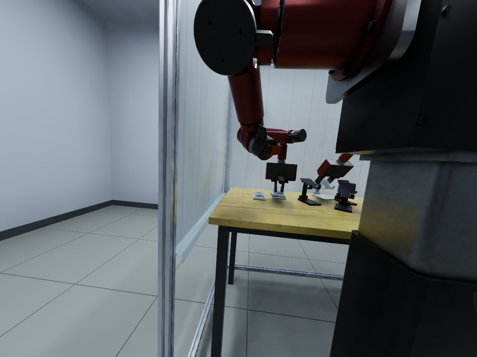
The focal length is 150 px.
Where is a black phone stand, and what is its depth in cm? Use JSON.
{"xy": [345, 206], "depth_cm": 74.1}
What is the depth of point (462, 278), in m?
0.229
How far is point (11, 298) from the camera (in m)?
0.910
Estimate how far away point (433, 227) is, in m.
0.226
